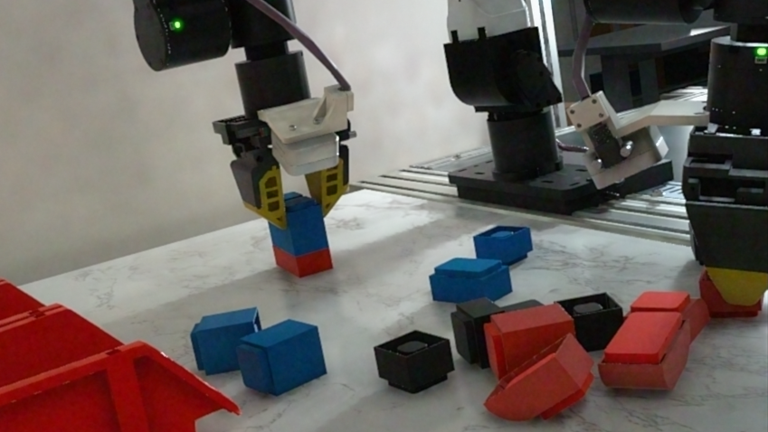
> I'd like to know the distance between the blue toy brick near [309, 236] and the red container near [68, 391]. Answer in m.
approximately 0.394 m
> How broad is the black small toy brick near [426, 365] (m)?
approximately 0.045 m
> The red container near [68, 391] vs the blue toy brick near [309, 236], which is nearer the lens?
the red container
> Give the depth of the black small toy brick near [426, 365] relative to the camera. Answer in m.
approximately 0.541 m
